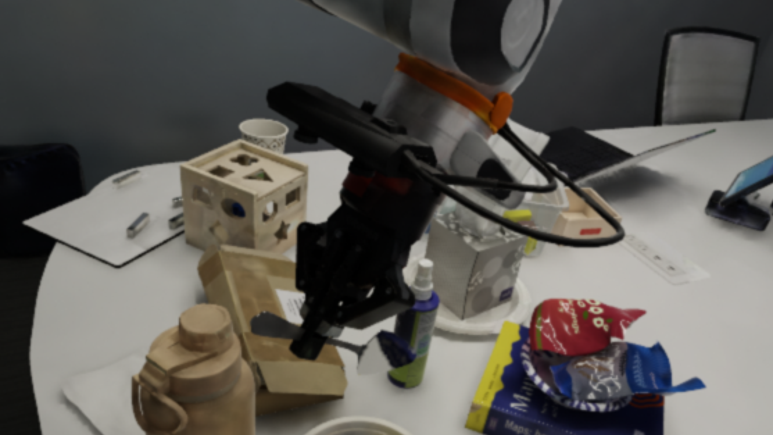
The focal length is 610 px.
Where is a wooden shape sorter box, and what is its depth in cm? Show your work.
Location: (262, 228)
Endpoints: (181, 193), (306, 198)
Size in the image = √((306 − 181)² + (198 − 193)²) = 125 px
Physical size ≈ 19.4 cm
Depth = focal length × physical size ÷ size in the image = 610 × 19.4 ÷ 125 = 94.7 cm
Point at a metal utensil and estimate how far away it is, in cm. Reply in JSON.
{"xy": [376, 362], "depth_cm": 56.8}
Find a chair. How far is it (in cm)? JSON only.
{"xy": [682, 93], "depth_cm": 209.1}
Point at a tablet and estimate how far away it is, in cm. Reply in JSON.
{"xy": [772, 168], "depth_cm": 137.3}
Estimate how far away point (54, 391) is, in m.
0.728
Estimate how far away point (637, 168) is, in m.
1.650
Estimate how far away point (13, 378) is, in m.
1.696
